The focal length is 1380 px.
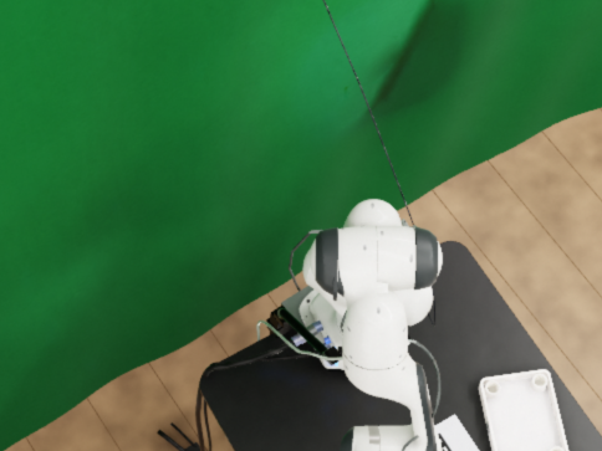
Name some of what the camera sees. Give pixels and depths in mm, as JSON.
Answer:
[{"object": "white tabletop", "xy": [518, 416], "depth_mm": 2891}]

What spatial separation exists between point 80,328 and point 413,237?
126.9 centimetres

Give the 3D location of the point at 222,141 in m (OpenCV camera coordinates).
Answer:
(-0.169, -0.181, 2.959)

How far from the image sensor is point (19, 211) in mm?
2694

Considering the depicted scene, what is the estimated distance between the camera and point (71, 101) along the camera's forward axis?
8.128 ft

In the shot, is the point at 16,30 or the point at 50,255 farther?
the point at 50,255

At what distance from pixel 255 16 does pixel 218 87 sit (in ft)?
0.60

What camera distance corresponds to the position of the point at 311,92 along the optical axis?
3.06m

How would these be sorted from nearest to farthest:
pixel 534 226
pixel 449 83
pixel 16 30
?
pixel 16 30 < pixel 449 83 < pixel 534 226

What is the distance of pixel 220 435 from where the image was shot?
11.961 ft

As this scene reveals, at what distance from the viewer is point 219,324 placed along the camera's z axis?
12.417 feet

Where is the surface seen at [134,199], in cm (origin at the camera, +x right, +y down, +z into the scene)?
(-35.3, -5.6, 293.4)

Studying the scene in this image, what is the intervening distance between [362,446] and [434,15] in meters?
1.10

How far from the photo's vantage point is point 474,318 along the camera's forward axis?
2997 millimetres

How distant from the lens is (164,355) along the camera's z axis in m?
3.75

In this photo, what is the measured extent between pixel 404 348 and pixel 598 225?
177.3 cm

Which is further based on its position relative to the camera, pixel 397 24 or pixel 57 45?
pixel 397 24

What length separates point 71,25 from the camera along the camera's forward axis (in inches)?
90.79
